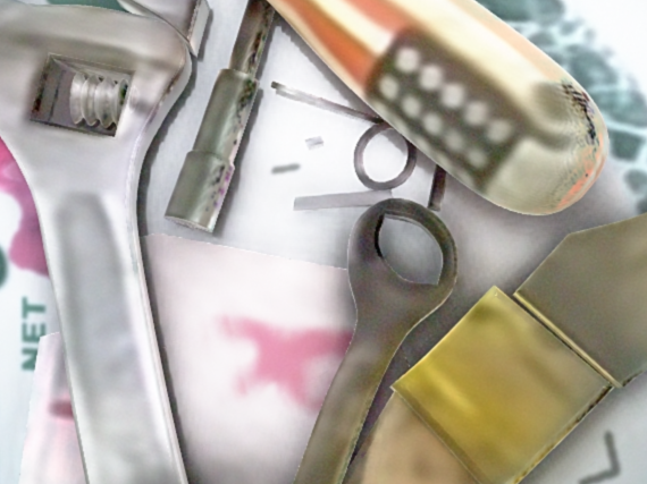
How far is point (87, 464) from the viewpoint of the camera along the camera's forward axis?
0.23 m

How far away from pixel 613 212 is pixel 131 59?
11.4cm

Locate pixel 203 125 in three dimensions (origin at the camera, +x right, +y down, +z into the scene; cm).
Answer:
(-2.7, -2.6, 24.8)

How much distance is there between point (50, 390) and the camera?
247 millimetres

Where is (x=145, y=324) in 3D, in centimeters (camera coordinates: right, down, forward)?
(-3.8, 1.8, 23.5)

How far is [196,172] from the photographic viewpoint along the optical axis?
0.24 m

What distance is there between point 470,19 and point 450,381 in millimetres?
75

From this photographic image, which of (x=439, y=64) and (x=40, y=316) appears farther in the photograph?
(x=40, y=316)

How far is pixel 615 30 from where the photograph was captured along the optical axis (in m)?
0.25

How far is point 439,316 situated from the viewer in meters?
0.25

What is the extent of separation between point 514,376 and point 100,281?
90 millimetres

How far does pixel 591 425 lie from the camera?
237 millimetres

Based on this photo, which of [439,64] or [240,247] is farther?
[240,247]

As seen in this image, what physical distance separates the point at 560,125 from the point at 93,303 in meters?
0.10

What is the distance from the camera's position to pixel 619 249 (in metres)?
0.23

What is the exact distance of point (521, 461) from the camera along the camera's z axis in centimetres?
22.7
